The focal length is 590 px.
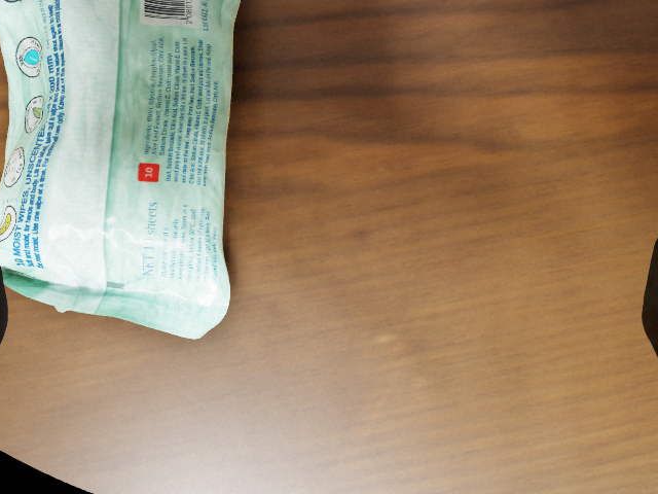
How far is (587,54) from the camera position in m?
0.212

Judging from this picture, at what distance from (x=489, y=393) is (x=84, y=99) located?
0.500 feet

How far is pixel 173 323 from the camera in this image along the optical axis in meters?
0.177

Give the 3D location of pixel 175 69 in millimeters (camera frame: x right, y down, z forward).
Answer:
(-46, -52, 176)

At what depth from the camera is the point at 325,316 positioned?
0.195 meters

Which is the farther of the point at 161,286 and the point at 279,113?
the point at 279,113

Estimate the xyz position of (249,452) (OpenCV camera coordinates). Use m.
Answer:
(-0.025, 0.065, 0.188)

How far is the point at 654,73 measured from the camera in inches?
8.35

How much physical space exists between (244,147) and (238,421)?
0.296ft

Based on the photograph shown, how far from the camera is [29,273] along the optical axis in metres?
0.173

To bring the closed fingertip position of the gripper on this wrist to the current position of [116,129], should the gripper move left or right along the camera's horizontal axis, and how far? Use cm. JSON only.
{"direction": "left", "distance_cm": 5.9}

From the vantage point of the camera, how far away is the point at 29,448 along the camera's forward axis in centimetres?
18.6

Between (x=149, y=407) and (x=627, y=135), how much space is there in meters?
0.186

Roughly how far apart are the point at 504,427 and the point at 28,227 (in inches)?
6.14

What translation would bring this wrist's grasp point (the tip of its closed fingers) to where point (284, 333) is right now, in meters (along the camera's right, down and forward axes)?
(-0.013, 0.022, 0.100)

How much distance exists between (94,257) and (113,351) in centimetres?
3.7

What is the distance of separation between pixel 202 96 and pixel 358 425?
0.113 meters

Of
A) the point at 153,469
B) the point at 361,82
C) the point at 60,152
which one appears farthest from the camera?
the point at 361,82

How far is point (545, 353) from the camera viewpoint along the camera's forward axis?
0.643 feet

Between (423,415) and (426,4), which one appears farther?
(426,4)

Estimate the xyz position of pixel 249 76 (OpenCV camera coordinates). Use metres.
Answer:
(-0.028, -0.059, 0.206)

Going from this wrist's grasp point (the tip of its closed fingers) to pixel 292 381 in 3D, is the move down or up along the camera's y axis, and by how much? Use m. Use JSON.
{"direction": "down", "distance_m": 0.037}

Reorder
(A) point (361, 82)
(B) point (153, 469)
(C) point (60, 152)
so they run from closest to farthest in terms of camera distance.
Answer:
(C) point (60, 152), (B) point (153, 469), (A) point (361, 82)

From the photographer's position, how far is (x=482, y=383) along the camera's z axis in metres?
0.194

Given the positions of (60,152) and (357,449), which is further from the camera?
(357,449)

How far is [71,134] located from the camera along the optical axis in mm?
166

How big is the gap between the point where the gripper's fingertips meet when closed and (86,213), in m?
0.099
